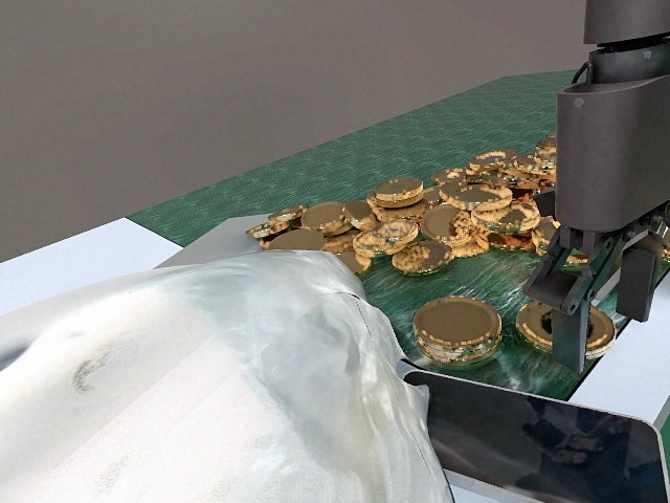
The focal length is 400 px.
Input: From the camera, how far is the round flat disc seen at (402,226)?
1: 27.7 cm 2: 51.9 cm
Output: 2
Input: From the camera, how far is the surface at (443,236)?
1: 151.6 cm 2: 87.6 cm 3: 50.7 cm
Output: 3
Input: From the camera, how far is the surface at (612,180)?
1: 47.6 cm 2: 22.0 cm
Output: 2
